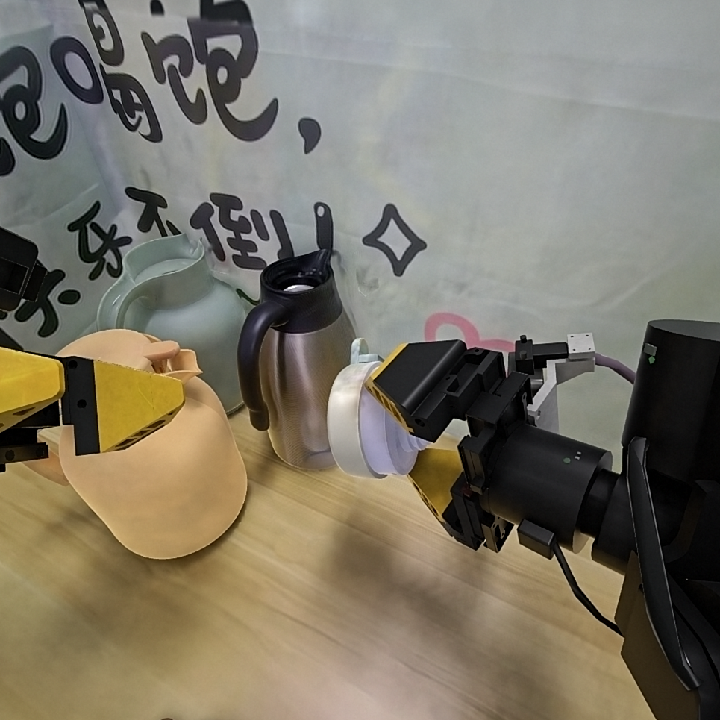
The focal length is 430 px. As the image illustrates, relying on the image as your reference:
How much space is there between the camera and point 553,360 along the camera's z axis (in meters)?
0.280

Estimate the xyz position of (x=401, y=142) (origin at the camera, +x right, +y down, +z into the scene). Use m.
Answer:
(0.036, -0.189, 0.372)

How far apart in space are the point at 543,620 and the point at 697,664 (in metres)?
0.376

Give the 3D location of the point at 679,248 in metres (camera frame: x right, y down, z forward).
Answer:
(0.234, -0.081, 0.310)

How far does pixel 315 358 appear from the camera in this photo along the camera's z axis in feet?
1.477

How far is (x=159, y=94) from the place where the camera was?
441 millimetres

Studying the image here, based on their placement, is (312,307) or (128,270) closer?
(312,307)

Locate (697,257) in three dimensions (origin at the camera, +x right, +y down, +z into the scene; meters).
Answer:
(0.248, -0.075, 0.310)

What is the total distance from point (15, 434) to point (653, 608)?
31.8 cm

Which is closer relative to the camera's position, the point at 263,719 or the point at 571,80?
the point at 571,80

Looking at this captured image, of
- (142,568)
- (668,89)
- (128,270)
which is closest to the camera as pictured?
(668,89)

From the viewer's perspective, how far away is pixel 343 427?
11.17 inches

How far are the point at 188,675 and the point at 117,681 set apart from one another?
6.6 centimetres

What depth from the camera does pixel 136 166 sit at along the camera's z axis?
1.758 feet

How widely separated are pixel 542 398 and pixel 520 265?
17.4 centimetres

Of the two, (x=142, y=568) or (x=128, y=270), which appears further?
(x=128, y=270)

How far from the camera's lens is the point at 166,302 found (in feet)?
1.683

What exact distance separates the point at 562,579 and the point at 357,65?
21.40 inches

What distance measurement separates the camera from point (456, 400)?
0.228 m

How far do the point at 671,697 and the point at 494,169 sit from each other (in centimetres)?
34.1

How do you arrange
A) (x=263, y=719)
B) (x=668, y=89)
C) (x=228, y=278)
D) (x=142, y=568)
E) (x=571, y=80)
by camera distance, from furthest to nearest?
(x=228, y=278) → (x=142, y=568) → (x=263, y=719) → (x=571, y=80) → (x=668, y=89)

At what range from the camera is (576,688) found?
0.396m

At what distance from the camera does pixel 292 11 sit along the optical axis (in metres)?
0.328
